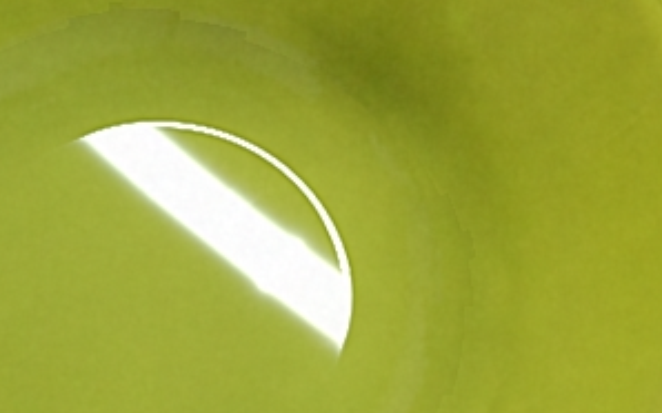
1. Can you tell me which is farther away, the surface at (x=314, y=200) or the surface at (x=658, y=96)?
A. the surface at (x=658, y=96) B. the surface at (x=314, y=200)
B.
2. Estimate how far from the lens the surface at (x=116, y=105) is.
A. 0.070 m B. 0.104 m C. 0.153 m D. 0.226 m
C.
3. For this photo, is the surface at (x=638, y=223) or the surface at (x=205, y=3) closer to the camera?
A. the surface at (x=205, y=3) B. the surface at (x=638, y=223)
B.
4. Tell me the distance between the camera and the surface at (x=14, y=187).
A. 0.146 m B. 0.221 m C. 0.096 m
A.
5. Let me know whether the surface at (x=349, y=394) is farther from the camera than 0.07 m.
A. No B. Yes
B.
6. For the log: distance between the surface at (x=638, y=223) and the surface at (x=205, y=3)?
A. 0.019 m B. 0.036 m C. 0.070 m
C.
